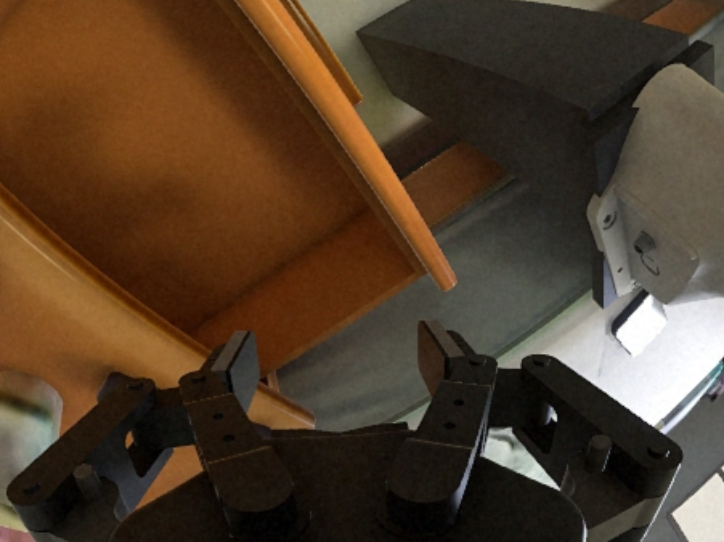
**Question:** Taking the point at (458, 339) as the reference, how far behind it is the point at (557, 169) in depth? Use mm. Tell me briefly.
**Answer:** Around 160 mm, I think.

**Question:** how far apart the point at (392, 436) and the point at (490, 299)
Use mm. Tell me briefly.
**Answer:** About 369 mm, straight-line.

**Question:** How far is it from the point at (111, 175) over to the point at (276, 412)? Use mm. Tell me briefly.
**Answer:** Around 280 mm, point to point.

**Question:** What's the depth to the point at (490, 299)? Use mm. Tell me briefly.
**Answer:** 422 mm from the camera.

